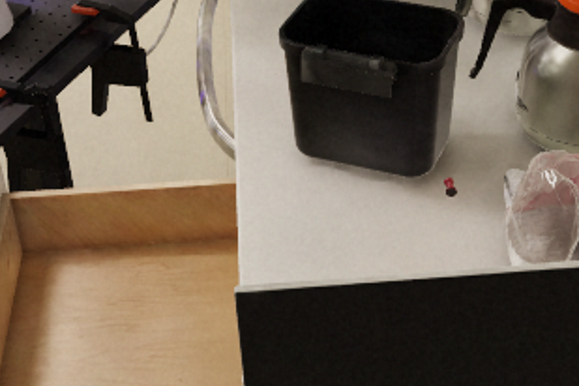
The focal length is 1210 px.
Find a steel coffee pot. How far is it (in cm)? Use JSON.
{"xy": [576, 85], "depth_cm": 132.9}
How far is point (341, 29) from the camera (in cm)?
142.2
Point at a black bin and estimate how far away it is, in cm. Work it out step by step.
Pixel: (388, 102)
Edge pixels: (286, 70), (453, 97)
Apparent size = sqrt((453 - 286)^2 + (97 - 70)^2) = 169 px
Actual size ≈ 19.0 cm
Distance from the camera = focal length * actual size / apparent size = 1210 * 19.0 / 169 = 136.0 cm
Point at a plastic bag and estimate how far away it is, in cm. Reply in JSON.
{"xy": [559, 193], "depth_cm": 112.6}
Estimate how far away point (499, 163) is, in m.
1.388
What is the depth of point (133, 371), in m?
1.381
